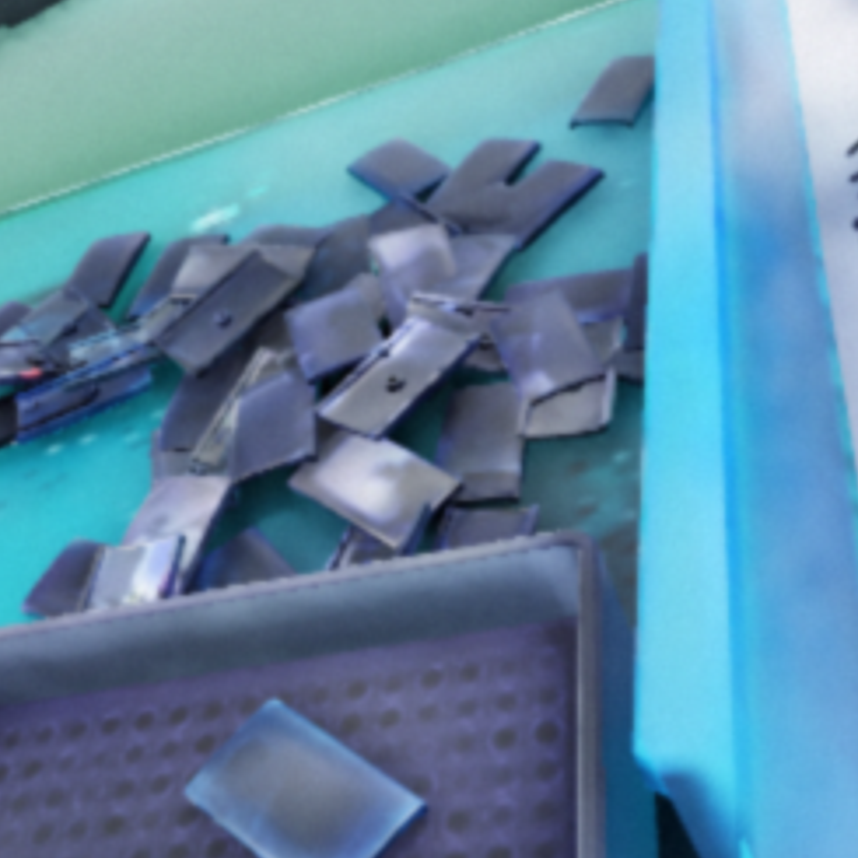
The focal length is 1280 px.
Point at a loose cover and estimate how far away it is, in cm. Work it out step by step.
Position in the image: (341, 803)
Edges: (259, 855), (347, 749)
Size in pixels = sqrt((347 - 259)^2 + (855 - 749)^2) = 138 px
True size: about 1.5 cm
Depth = focal length * true size / size in pixels = 1280 * 1.5 / 138 = 13.9 cm
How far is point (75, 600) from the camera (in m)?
0.205
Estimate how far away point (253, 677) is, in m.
0.165
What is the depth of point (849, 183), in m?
0.224
